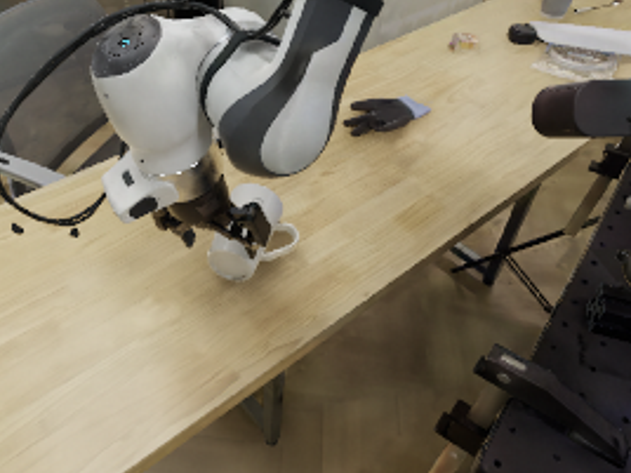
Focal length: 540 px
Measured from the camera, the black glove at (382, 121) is 1.066 m away.
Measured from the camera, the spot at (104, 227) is 0.819 m away.
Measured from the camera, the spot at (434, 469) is 0.576 m away.
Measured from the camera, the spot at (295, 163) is 0.450 m away.
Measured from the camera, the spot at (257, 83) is 0.419 m away.
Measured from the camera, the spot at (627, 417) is 0.441 m away.
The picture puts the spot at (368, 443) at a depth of 1.334 m.
